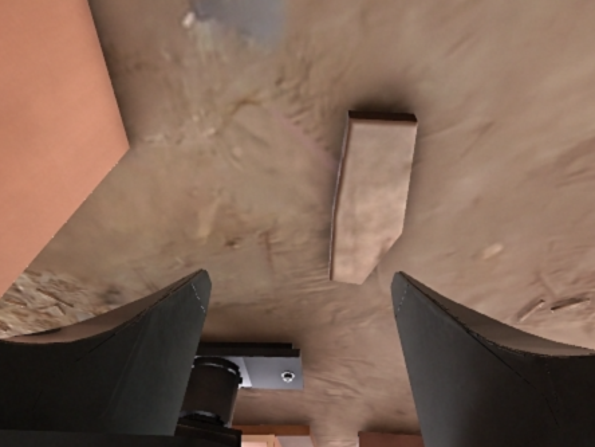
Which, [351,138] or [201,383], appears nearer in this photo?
[351,138]

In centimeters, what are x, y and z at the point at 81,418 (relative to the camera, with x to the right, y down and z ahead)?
(-4.3, 3.9, 7.2)

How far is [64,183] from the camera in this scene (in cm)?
19.8

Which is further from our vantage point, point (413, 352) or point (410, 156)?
point (410, 156)

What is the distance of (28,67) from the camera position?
0.168m

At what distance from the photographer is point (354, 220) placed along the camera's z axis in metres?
0.282

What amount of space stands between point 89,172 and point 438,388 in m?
0.217

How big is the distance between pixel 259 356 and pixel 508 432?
14.20 inches

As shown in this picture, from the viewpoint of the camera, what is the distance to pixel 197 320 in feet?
0.452

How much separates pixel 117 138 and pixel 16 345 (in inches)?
8.72

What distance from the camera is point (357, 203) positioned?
27.1 cm

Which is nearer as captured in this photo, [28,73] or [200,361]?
[28,73]

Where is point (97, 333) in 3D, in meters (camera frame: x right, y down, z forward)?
(-0.043, 0.024, 0.078)

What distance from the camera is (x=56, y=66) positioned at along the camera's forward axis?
7.33 inches

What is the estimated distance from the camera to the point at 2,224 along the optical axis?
0.158 m

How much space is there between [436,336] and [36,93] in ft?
0.662

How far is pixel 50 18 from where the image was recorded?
0.589 feet

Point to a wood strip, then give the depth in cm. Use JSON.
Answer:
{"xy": [378, 212], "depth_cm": 27.6}
